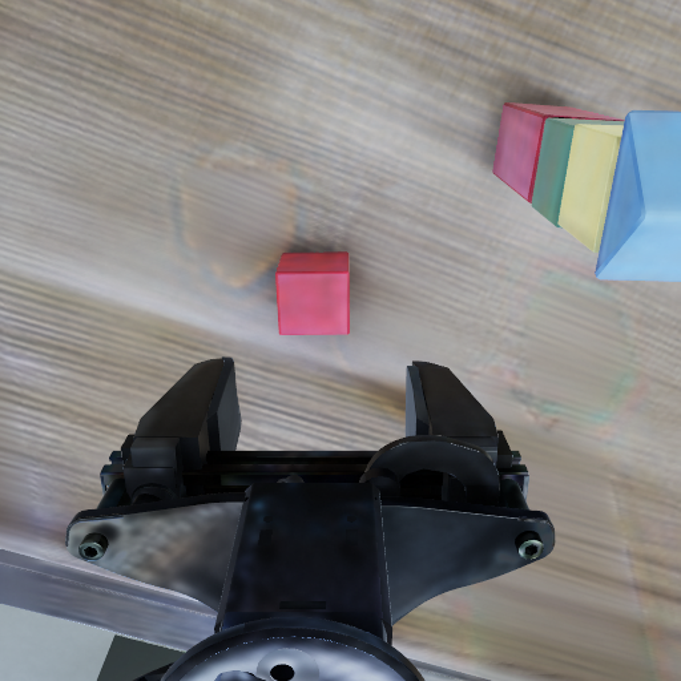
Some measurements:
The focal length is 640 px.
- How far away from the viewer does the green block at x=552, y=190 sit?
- 198 mm
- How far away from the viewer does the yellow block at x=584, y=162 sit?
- 172 mm
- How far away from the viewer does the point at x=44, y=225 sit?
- 287 mm
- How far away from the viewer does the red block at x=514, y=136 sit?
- 244 mm
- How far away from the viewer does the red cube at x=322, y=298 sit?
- 268 mm
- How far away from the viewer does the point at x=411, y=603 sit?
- 142 mm
